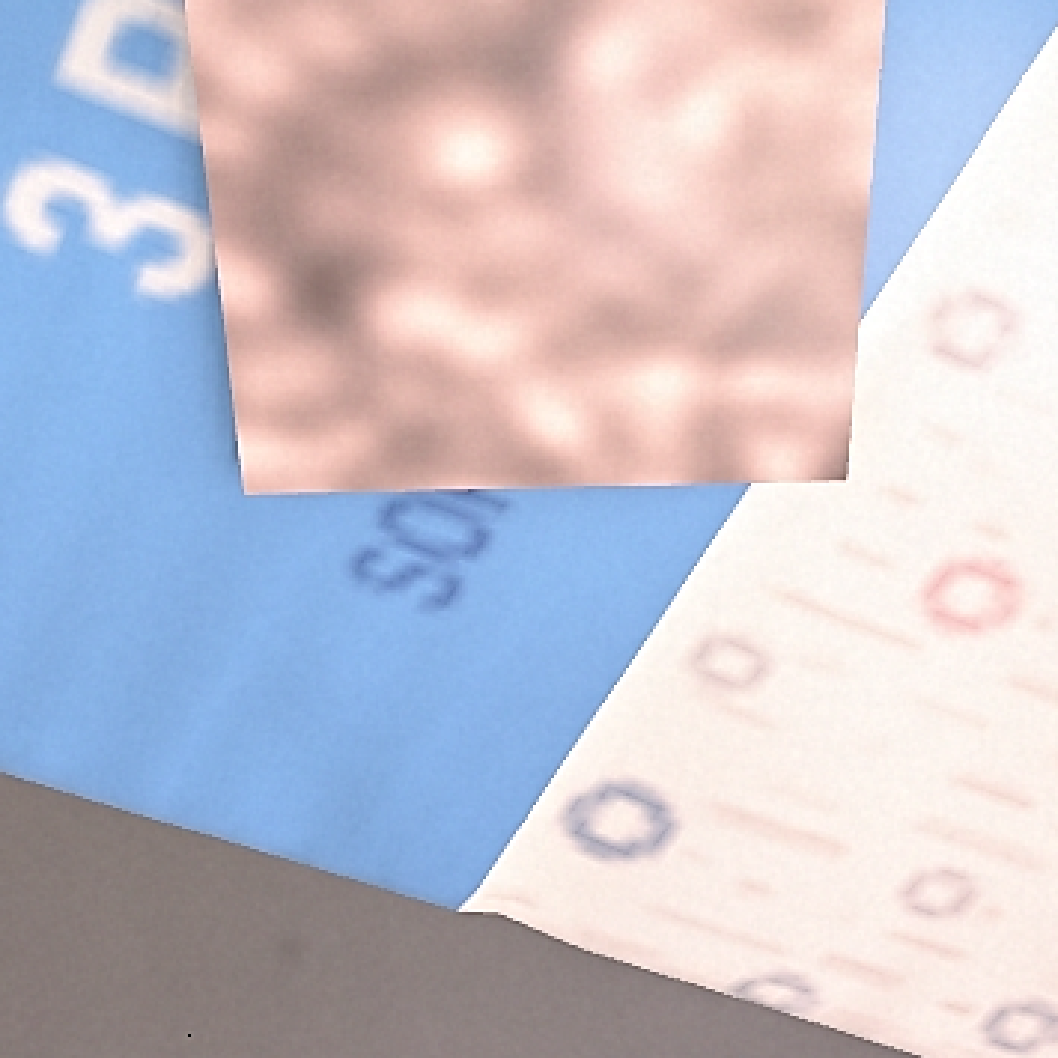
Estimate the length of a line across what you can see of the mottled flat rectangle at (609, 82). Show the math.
Real size ≈ 4.6 cm
Edge pixels: (194, 86), (879, 80)
Size in pixels = √((879 − 194)² + (86 − 80)²) = 685 px
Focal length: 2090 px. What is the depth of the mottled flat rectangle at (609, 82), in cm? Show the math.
Depth = focal length × real size / size in pixels = 2090 × 4.6 / 685 = 14.0 cm
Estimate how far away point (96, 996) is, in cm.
32.3
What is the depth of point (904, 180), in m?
0.146
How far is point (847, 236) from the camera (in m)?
0.148
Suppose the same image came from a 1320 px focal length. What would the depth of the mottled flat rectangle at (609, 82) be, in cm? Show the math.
Depth = focal length × real size / size in pixels = 1320 × 4.6 / 685 = 8.9 cm
